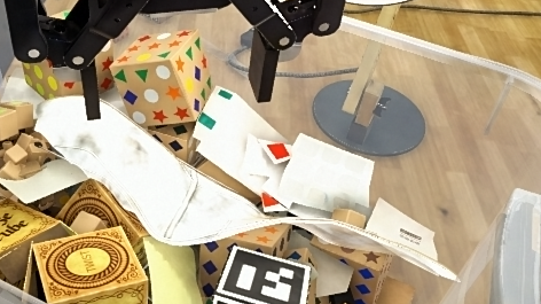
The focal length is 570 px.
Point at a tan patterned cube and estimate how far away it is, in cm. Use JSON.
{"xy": [159, 83], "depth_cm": 43.6}
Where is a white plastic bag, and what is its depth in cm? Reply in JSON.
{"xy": [146, 172], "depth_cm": 41.2}
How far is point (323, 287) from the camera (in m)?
0.432
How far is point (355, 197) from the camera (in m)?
0.447
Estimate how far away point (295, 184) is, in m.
0.456
